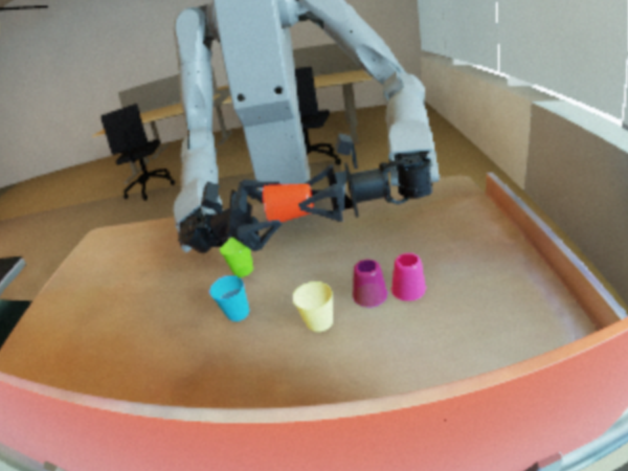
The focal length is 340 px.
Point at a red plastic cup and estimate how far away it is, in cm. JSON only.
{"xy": [286, 194], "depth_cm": 60.1}
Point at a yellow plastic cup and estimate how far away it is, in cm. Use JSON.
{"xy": [320, 295], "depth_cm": 66.7}
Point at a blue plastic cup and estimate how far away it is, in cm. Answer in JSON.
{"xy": [228, 301], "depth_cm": 63.4}
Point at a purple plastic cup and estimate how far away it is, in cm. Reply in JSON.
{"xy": [364, 284], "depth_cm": 66.6}
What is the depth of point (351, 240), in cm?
91.5
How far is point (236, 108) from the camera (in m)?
0.986
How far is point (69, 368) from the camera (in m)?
0.521
